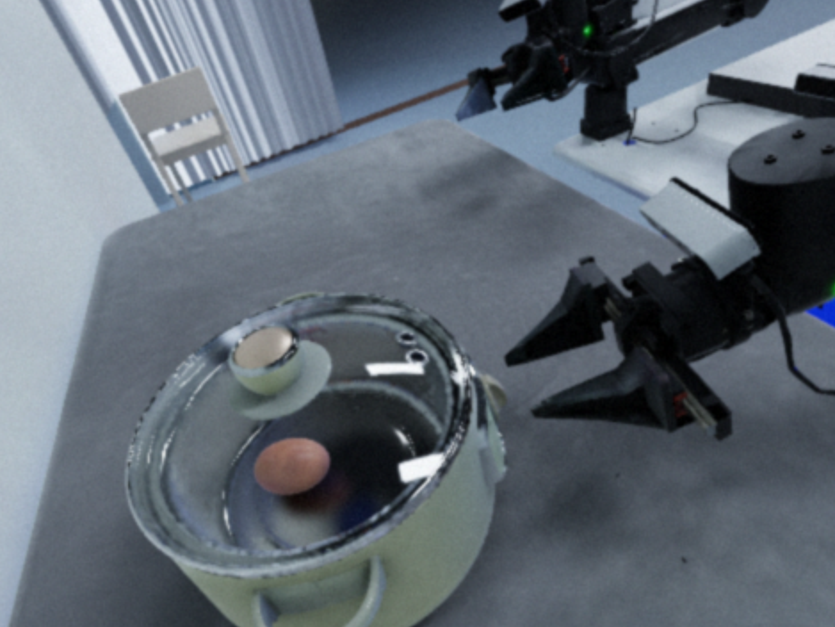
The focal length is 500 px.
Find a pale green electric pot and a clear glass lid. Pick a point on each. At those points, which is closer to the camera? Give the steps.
Pale green electric pot: at (371, 604), depth ~ 24.6 cm
Clear glass lid: at (267, 401), depth ~ 30.7 cm
Depths: 24.6 < 30.7
Closer: pale green electric pot
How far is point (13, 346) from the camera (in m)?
0.60
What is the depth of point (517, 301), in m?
0.57
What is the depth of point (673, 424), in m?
0.31
